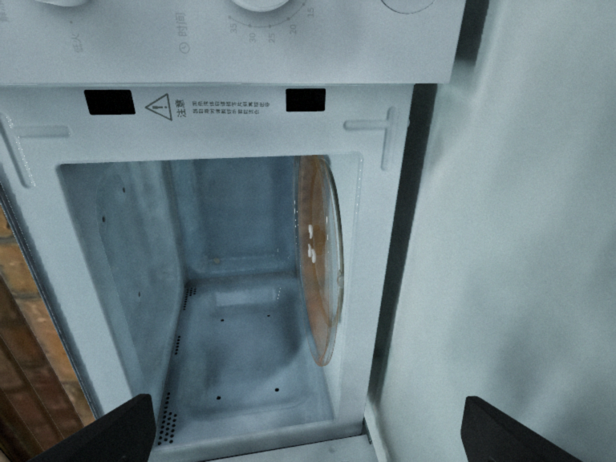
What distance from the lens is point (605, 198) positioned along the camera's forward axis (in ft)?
0.412

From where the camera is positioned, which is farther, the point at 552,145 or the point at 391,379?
the point at 391,379

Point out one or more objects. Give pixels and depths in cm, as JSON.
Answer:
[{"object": "turntable plate", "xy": [314, 258], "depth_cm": 38.6}]

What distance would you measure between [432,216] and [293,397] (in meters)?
0.279

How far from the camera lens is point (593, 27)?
0.413ft

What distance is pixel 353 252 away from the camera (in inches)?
10.41

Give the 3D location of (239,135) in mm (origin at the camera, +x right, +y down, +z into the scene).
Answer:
(-40, -55, 209)

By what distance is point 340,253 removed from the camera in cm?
30.2

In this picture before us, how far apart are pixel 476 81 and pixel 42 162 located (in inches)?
9.39

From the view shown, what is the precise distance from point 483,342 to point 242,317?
38.7 cm

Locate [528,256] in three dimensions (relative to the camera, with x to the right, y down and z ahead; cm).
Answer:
(10.0, 1.1, 16.3)

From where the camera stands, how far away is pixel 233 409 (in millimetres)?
398

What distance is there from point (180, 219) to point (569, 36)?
46.4 cm

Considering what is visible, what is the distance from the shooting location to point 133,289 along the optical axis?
0.389 meters

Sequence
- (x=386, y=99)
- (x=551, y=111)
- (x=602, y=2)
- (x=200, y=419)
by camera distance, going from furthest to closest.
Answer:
(x=200, y=419), (x=386, y=99), (x=551, y=111), (x=602, y=2)

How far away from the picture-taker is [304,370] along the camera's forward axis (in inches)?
16.81

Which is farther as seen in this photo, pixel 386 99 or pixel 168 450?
pixel 168 450

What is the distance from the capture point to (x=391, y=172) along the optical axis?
0.237 meters
